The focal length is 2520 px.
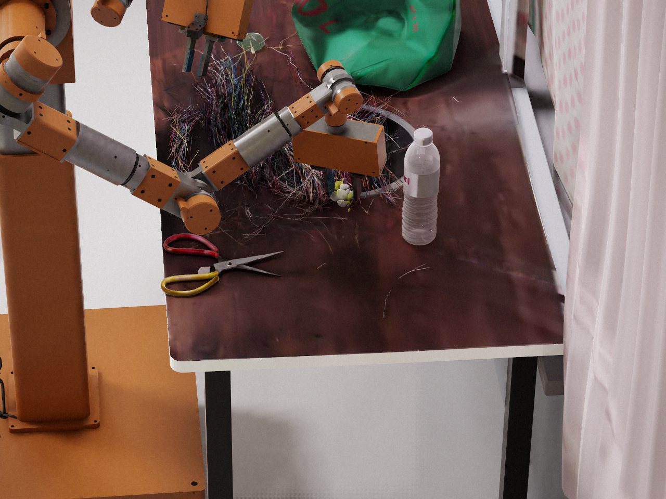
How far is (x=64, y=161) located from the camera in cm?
449.3

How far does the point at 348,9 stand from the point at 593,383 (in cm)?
129.2

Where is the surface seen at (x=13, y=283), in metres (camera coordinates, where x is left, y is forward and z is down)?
(0.589, 4.650, 0.063)

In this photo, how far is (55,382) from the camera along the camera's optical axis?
15.765 ft

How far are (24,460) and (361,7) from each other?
44.08 inches

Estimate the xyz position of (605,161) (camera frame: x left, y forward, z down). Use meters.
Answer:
(-0.423, 3.908, -0.137)

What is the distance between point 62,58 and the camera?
168.69 inches

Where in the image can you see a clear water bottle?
[425, 220]

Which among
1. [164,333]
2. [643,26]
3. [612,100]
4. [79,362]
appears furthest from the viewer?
[164,333]

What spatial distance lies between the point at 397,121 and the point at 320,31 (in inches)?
11.10

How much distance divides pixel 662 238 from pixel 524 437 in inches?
43.77

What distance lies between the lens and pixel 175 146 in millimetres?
4752

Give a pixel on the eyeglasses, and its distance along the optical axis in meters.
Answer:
[255,42], 5.055 meters

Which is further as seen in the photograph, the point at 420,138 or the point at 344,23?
the point at 344,23

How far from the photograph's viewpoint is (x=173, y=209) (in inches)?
165.55

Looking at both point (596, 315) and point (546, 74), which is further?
point (546, 74)

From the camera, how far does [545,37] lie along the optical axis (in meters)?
4.94

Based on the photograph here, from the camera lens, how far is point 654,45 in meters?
3.44

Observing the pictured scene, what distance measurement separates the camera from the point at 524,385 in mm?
4465
